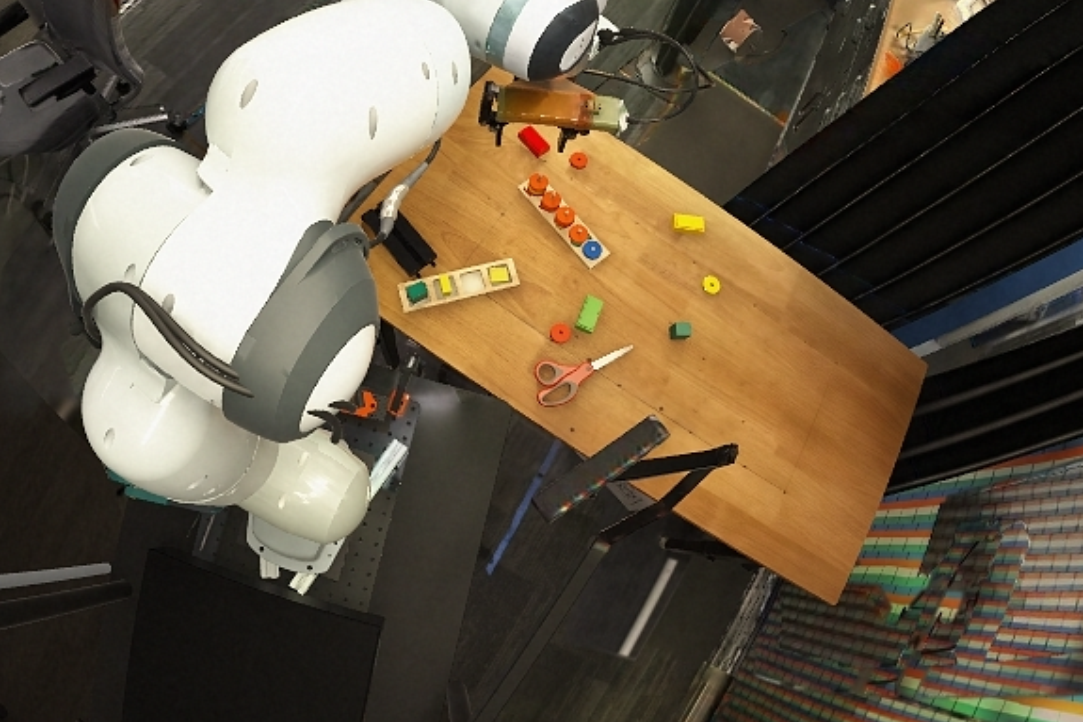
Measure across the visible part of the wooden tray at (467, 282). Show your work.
Actual size ≈ 21.2 cm
Edge pixels: (401, 299), (515, 271)
Size in the image = √((515 - 401)² + (299 - 271)²) = 117 px
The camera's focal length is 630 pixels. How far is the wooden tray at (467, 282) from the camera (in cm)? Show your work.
Depth = focal length × actual size / size in the image = 630 × 21.2 / 117 = 114.2 cm
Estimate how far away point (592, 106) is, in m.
0.651
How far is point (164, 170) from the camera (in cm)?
27.1
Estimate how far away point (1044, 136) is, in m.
0.819
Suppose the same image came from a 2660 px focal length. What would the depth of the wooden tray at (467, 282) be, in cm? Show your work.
Depth = focal length × actual size / size in the image = 2660 × 21.2 / 117 = 482.0 cm
